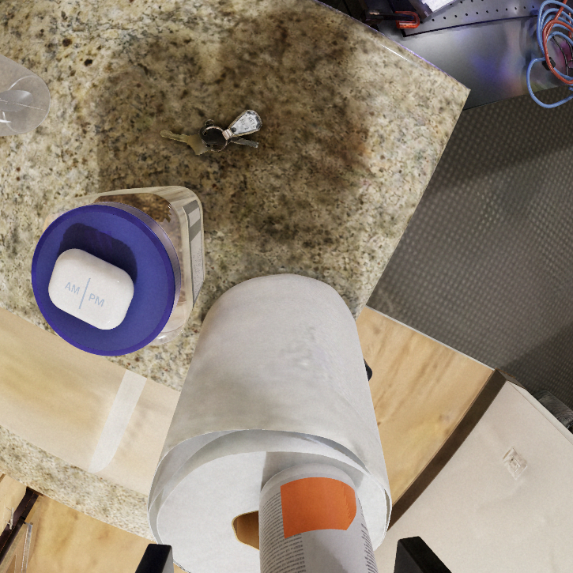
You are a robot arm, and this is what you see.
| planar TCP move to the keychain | 0.04 m to the left / 0.27 m up |
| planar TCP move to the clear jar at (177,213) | 0.07 m to the left / 0.16 m up |
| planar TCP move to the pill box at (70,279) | 0.13 m to the left / 0.11 m up |
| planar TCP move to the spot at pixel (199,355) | 0.05 m to the left / 0.06 m up |
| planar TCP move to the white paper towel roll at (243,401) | 0.02 m to the left / 0.04 m up |
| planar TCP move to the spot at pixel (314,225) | 0.06 m to the right / 0.19 m up |
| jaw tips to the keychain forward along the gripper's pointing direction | 0.25 m |
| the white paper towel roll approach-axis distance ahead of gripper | 0.09 m |
